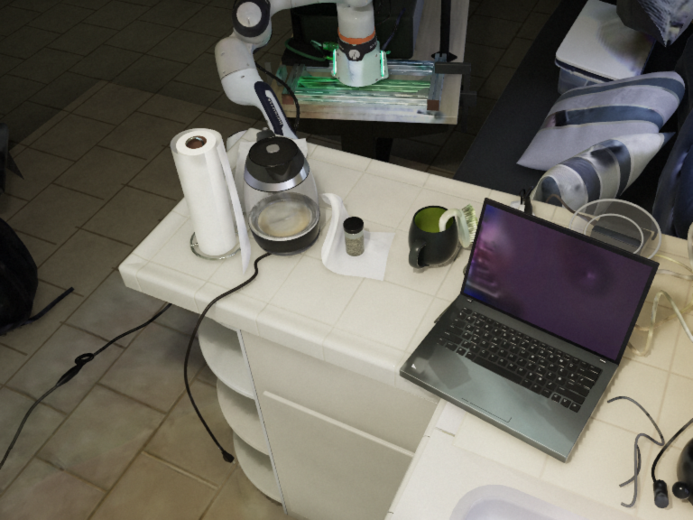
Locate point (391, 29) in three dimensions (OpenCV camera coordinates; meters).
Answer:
(0.149, -0.770, 2.464)

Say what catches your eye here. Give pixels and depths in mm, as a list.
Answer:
- laptop (521, 310): 1414 mm
- clear electric kettle (279, 201): 1493 mm
- white curled sheet (334, 245): 1593 mm
- white paper towel roll (207, 171): 1468 mm

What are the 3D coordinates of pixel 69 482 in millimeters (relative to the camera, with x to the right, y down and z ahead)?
(-864, 693, 2299)

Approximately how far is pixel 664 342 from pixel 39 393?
2043 millimetres

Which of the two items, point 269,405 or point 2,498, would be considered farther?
point 2,498

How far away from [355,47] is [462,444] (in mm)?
1381

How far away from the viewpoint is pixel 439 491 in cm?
121.2

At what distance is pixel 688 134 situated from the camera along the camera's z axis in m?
2.087

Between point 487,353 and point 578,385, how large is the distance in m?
0.169

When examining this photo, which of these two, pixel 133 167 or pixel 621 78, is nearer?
pixel 621 78

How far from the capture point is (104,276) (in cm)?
292.2

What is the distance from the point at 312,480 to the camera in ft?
6.203

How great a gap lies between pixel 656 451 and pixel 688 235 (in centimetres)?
45.2

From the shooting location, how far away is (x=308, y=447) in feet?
5.799

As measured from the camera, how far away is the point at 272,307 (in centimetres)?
151.5

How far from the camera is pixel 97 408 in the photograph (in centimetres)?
248.6

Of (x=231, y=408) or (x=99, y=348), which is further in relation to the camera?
(x=99, y=348)

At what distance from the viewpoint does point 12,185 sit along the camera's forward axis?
3.368 meters
